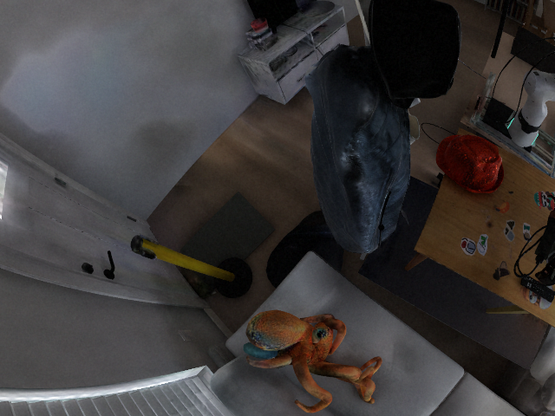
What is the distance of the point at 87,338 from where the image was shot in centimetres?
65.4

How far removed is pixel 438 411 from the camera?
2.570 ft

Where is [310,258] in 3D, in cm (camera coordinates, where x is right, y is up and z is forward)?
(16.9, -25.6, 128.2)

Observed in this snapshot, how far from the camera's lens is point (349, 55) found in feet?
1.305

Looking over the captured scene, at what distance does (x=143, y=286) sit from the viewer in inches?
51.23

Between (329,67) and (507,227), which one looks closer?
(329,67)

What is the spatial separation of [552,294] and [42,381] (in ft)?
4.853

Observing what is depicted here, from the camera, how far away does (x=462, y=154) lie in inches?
24.88

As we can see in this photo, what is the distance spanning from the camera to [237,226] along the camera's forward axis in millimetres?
1964

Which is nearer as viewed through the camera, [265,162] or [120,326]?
[120,326]

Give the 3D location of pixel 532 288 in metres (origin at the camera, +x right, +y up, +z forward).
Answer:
(0.758, -0.239, 0.476)

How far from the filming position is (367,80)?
1.293ft

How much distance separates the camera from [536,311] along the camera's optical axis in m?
0.453

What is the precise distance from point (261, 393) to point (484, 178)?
1109mm

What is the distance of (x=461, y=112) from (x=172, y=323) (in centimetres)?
266.9

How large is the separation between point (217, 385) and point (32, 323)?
718 mm

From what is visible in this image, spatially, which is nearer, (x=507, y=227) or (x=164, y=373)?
(x=507, y=227)

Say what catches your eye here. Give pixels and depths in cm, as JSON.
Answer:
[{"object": "blue gray jacket", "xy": [378, 159], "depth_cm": 52.9}, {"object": "black hat", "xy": [420, 53], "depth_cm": 30.0}, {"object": "red hat", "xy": [461, 165], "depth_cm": 64.6}]
